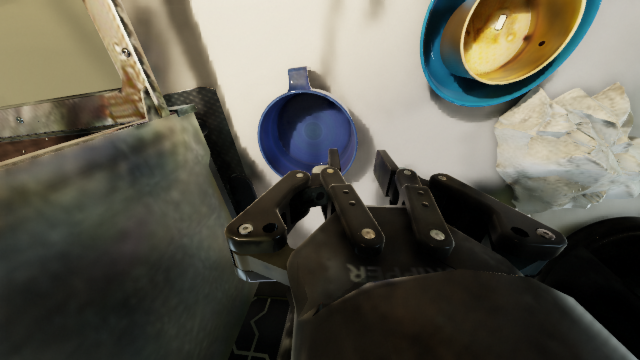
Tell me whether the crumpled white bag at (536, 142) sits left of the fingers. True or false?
false
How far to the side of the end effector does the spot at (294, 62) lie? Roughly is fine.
6 cm to the left
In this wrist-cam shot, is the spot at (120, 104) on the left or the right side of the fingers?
left
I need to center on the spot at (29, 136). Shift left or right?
left
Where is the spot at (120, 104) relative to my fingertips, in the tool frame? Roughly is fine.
22 cm to the left; 3 cm up; 5 cm forward
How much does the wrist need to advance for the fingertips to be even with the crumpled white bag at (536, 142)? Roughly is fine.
4 cm
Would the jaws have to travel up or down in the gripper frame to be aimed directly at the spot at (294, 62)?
up
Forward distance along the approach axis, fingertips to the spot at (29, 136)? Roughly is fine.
7 cm
